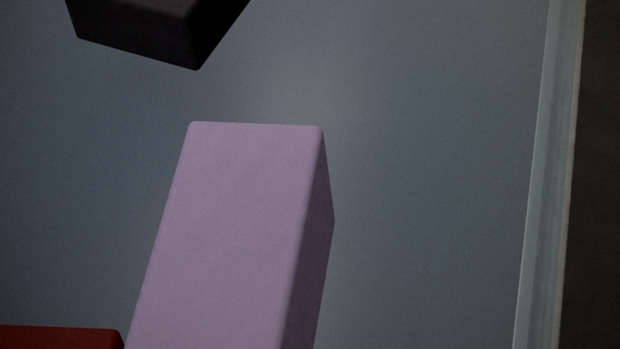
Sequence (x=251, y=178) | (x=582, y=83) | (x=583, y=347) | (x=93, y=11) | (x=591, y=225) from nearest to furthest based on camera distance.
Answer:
(x=251, y=178)
(x=93, y=11)
(x=583, y=347)
(x=591, y=225)
(x=582, y=83)

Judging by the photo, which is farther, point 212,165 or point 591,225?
point 591,225

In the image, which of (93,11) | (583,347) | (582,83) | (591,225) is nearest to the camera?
(93,11)

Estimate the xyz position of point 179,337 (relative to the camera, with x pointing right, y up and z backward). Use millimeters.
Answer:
(-73, -92, -674)

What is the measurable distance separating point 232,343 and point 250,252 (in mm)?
63

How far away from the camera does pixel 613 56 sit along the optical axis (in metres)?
2.009

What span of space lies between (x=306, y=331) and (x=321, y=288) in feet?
0.185

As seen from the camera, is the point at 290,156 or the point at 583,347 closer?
the point at 290,156

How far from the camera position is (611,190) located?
182.0cm

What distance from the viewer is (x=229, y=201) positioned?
2.418ft

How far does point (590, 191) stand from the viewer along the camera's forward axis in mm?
1824

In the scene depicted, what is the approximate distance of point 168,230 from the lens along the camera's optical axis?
72.6 centimetres

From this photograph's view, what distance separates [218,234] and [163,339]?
0.256ft

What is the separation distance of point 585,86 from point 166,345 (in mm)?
1422

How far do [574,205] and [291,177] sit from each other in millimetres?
1142

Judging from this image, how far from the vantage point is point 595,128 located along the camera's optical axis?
75.03 inches

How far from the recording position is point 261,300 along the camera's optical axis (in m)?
0.686

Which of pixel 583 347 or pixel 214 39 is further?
pixel 583 347

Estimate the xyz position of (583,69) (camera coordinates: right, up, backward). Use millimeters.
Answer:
(456, 174, -1994)

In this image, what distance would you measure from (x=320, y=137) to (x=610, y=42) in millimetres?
1375

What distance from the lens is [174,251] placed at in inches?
28.16

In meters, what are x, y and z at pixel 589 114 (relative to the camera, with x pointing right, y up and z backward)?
(0.449, 0.097, -1.928)

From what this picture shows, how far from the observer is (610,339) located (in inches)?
64.90
